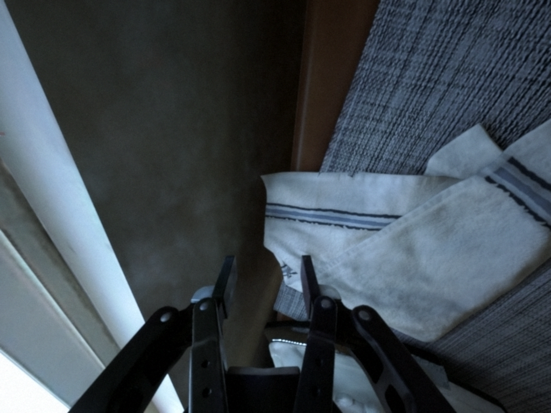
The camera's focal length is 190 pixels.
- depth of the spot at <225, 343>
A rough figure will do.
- 13 inches.
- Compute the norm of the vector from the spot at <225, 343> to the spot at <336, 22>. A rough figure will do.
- 17 inches.
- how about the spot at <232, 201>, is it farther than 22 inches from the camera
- No.
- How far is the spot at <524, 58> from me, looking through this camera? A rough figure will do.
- 4 inches.
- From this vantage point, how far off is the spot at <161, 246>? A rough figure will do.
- 6 inches.
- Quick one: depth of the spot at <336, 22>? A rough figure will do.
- 5 inches.
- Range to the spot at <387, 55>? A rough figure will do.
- 5 inches.
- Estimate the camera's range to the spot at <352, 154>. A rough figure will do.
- 6 inches.
